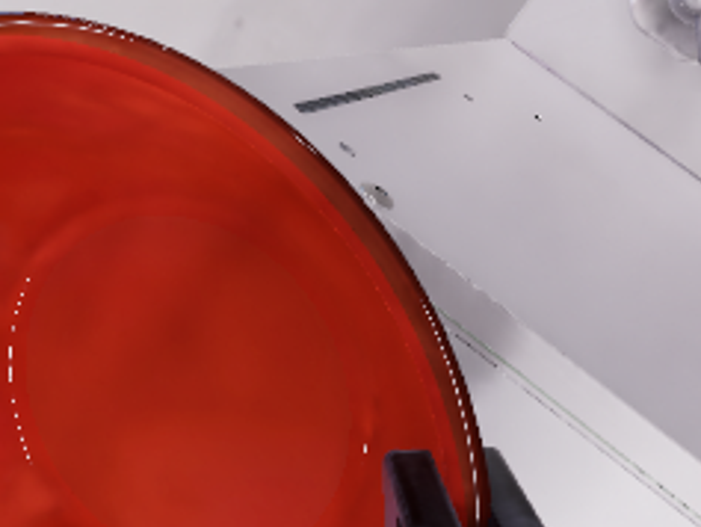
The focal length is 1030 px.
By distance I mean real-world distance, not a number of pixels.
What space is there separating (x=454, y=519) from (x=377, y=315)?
53 millimetres

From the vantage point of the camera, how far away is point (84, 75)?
0.554 feet

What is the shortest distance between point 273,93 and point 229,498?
98 mm

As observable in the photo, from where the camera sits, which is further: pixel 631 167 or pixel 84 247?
pixel 631 167

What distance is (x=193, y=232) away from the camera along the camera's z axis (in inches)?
8.30

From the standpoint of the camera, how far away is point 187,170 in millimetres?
200

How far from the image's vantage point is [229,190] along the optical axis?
199 millimetres

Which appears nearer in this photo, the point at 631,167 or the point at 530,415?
the point at 530,415

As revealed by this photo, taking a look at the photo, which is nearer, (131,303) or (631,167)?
(131,303)

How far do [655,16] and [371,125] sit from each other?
0.31 m

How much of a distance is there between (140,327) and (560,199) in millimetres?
168

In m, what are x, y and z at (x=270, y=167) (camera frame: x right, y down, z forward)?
(-0.014, -0.016, 0.179)

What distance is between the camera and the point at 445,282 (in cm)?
22.6

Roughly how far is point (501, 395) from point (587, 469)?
0.079ft

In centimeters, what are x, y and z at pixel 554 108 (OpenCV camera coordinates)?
(9.2, -7.0, 48.8)

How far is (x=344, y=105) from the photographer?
0.920ft

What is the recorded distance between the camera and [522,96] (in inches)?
18.20

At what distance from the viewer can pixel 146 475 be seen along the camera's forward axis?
228mm

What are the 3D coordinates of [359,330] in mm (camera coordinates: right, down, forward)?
(2, 13, 197)

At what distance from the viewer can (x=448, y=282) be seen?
226 millimetres

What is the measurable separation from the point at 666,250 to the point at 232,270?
0.21 m
